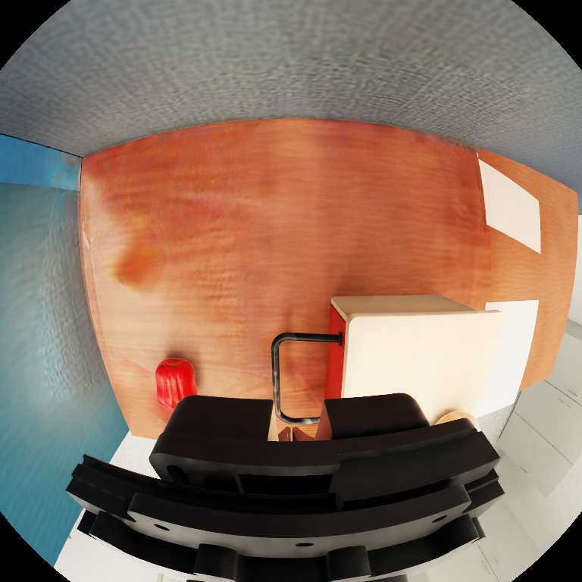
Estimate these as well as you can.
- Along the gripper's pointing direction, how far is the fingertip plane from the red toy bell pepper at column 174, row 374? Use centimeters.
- 8.5cm in the pointing direction.
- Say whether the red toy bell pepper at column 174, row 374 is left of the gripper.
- yes
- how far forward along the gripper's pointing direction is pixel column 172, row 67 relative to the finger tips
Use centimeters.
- Roughly 4.4cm.
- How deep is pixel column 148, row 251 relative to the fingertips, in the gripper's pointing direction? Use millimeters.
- I'd say 131mm.
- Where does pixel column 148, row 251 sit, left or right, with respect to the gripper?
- The answer is left.
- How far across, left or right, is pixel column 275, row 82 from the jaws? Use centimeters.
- Something like 1.1cm to the left.
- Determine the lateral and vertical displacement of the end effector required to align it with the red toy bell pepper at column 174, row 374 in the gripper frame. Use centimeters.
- You'd move 11.8cm to the left and 2.5cm down.
